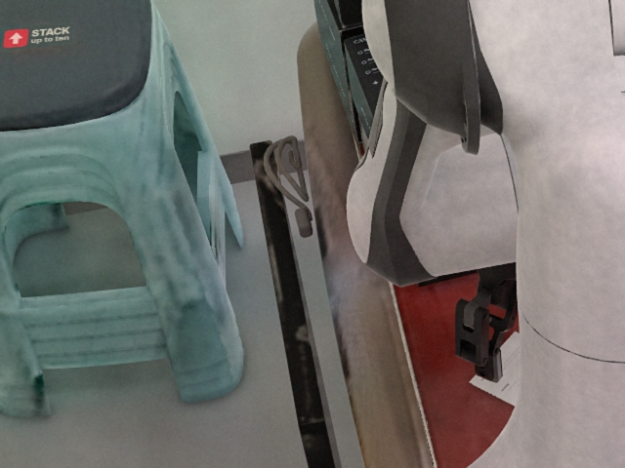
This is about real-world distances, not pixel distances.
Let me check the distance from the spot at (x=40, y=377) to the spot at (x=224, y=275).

0.31 m

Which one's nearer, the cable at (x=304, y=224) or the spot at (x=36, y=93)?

the cable at (x=304, y=224)

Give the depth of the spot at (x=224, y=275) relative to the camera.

2.59 m

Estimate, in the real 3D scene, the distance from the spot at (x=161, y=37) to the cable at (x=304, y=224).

0.69 m

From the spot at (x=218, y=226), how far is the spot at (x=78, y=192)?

0.32 m

